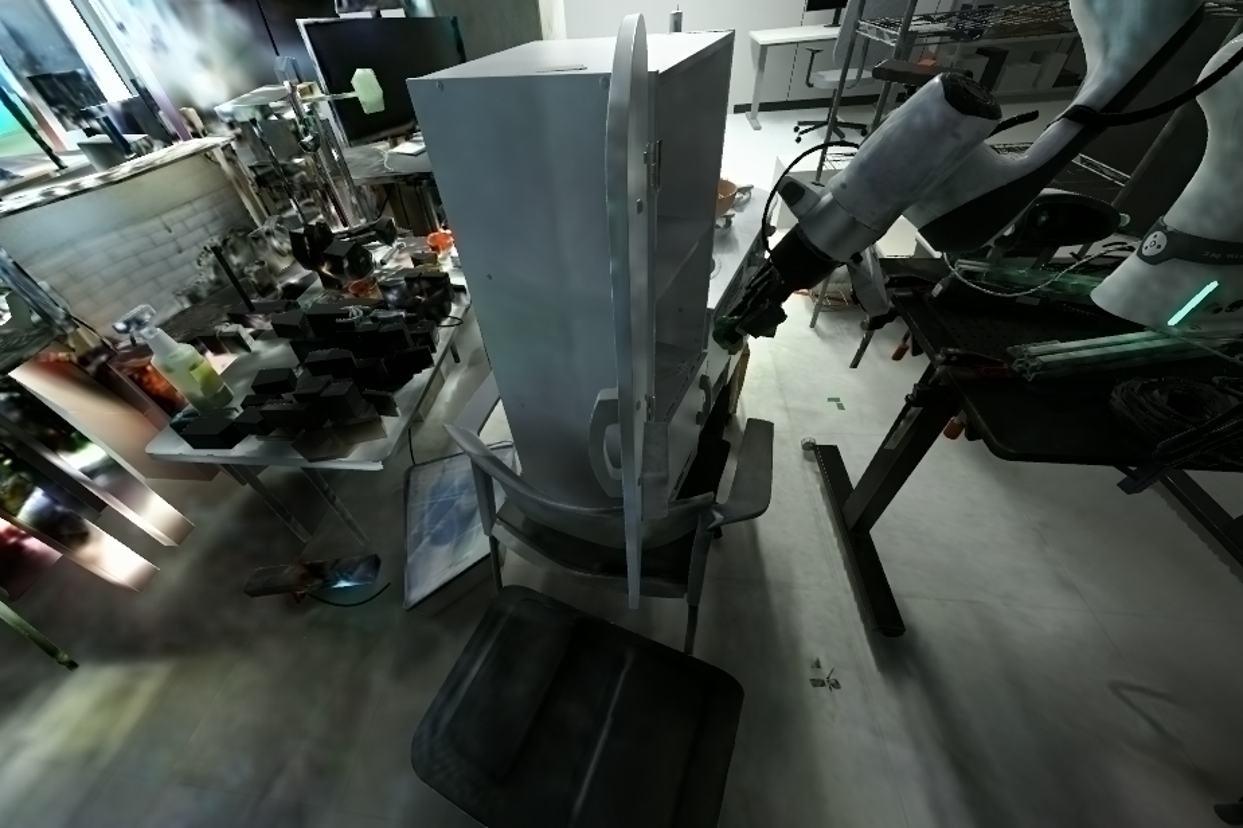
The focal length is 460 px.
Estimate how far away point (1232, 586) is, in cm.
120.1
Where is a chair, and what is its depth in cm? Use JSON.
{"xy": [598, 562], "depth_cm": 92.2}
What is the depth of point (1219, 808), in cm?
90.0
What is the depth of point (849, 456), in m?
1.612
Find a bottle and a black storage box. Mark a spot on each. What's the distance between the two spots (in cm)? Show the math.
Bottle: at (178, 366), depth ≈ 105.1 cm
Black storage box: at (629, 780), depth ≈ 80.7 cm
Difference across the image ≈ 125.1 cm
Depth difference = 105.1 - 80.7 = 24.4 cm
Total distance = √(difference across the image² + depth difference²) = √(125.1² + 24.4²) = 127.5 cm
